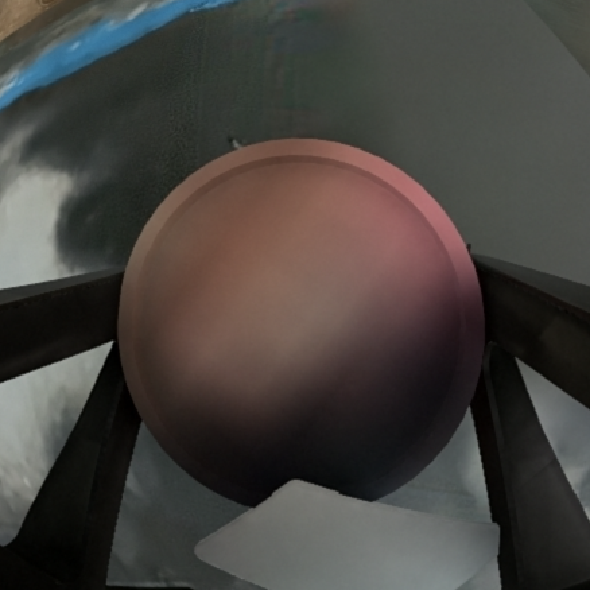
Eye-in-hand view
### I'm trying to figure out if the spot at (x=431, y=565) or the spot at (x=80, y=152) is closer to the camera. Which?
the spot at (x=431, y=565)

### How far into the scene is the spot at (x=148, y=104), counting from the camera?
roughly 149mm

### How much distance separates the camera from the short round container at (x=267, y=325)?
roughly 58mm

### The spot at (x=209, y=420) or the spot at (x=469, y=504): which one is farther away from the camera?
the spot at (x=469, y=504)

